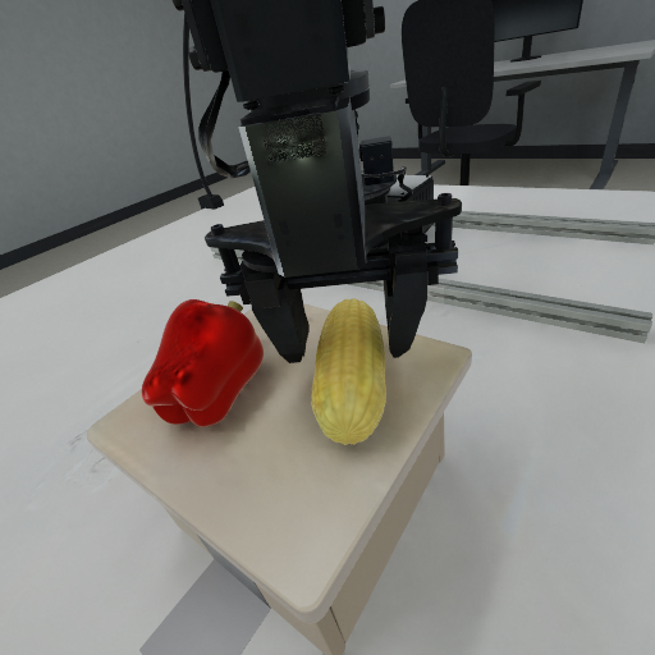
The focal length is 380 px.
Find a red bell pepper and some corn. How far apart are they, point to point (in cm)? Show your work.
Red bell pepper: pixel (202, 388), depth ≈ 17.1 cm
Corn: pixel (352, 362), depth ≈ 16.3 cm
Offset across the image ≈ 6.8 cm
Depth offset = 17.1 - 16.3 = 0.8 cm
Distance = √(offset across the image² + depth offset²) = √(6.8² + 0.8²) = 6.8 cm
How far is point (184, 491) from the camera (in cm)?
16.3
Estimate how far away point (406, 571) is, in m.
0.220
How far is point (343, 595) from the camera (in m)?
0.174
